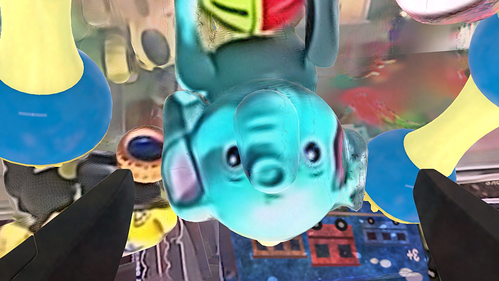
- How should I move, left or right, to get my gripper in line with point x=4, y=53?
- Left, as far as I can tell.
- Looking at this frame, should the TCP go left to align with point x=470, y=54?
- nope
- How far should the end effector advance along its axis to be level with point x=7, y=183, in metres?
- 0.095 metres or so.
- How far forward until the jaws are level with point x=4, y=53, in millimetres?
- 54 millimetres ahead.
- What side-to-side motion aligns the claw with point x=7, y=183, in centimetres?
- Around 15.7 centimetres left.
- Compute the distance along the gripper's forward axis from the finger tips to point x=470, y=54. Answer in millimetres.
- 88 millimetres in the pointing direction.
